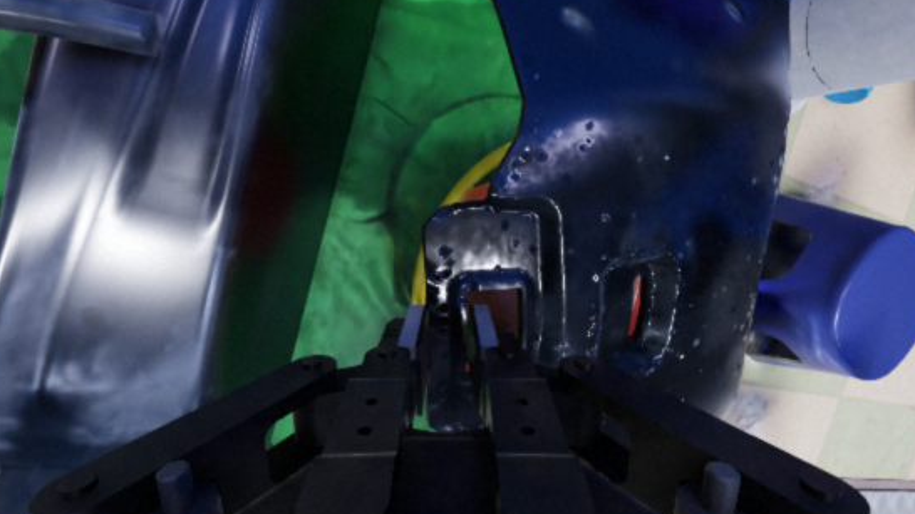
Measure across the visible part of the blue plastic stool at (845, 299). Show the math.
Actual size ≈ 18.4 cm
Edges: (831, 373), (863, 216)
Size in the image = √((863 - 831)² + (373 - 216)²) = 160 px
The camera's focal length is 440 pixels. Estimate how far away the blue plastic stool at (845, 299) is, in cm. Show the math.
Depth = focal length × actual size / size in the image = 440 × 18.4 / 160 = 50.6 cm
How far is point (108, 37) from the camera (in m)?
0.21
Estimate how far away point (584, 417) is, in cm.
10.5
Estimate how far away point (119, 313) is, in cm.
25.6
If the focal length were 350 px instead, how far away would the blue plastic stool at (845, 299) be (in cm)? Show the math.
Depth = focal length × actual size / size in the image = 350 × 18.4 / 160 = 40.2 cm
